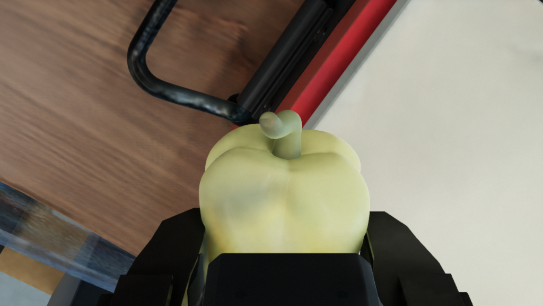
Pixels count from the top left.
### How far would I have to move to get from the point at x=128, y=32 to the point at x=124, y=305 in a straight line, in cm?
~21.3 centimeters.

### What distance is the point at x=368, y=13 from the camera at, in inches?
~9.3 inches.

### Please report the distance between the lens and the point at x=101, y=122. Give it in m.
~0.345 meters.

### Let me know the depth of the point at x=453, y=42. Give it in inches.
~8.8 inches.

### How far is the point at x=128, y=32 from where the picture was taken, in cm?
~32.4 centimeters.

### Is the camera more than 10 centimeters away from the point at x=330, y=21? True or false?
True.

